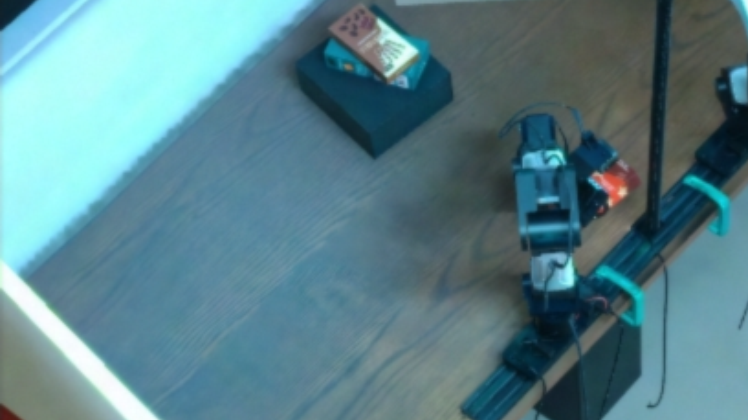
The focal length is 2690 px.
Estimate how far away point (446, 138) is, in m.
4.62
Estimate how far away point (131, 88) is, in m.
4.58
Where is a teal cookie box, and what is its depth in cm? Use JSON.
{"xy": [338, 54], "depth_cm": 456.7}
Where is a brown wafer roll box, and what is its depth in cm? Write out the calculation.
Location: (393, 57)
Opposite edges: (359, 61), (388, 26)
Size in pixels = √((388 - 359)² + (61 - 26)²) = 45 px
Actual size ≈ 7.9 cm
Distance from the camera = focal length × actual size / size in pixels = 2690 × 7.9 / 45 = 472.2 cm
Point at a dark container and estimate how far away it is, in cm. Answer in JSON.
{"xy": [347, 94], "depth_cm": 457.2}
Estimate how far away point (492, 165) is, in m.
4.58
